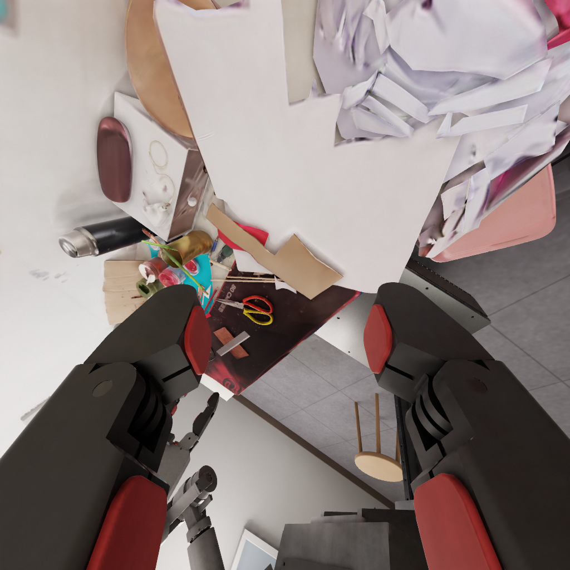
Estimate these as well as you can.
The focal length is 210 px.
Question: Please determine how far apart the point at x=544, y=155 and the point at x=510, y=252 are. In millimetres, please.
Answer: 982 mm

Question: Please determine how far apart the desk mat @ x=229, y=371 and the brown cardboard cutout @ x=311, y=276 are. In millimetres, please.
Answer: 616 mm

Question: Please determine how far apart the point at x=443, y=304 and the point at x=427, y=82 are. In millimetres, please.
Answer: 754 mm

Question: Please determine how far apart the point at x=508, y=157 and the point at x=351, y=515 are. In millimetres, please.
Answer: 582 mm

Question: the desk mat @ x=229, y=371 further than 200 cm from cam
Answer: No

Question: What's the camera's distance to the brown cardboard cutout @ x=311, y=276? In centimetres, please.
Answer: 48.6 cm

